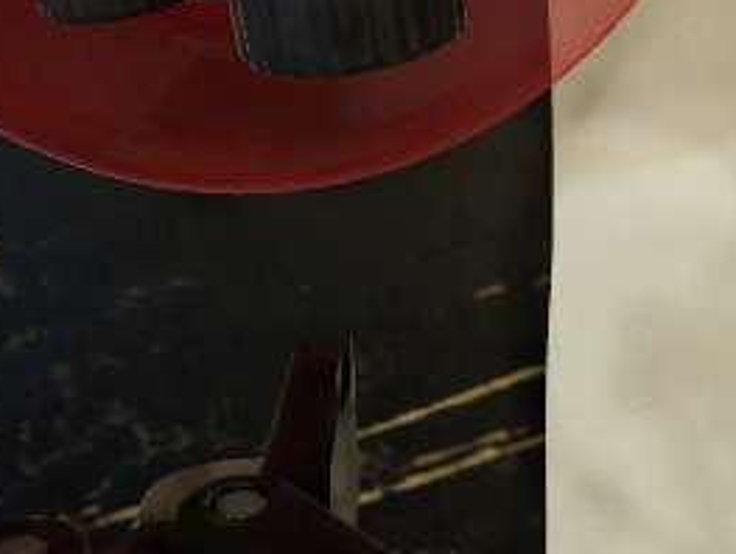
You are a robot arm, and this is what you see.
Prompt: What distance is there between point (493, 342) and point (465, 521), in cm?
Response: 3.5 centimetres

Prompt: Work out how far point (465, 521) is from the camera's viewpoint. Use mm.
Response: 225 millimetres

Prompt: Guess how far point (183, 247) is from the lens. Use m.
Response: 0.209 metres

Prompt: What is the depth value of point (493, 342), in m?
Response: 0.213 metres

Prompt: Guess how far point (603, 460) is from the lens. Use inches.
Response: 8.4 inches

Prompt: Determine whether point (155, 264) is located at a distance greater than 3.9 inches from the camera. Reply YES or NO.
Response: YES

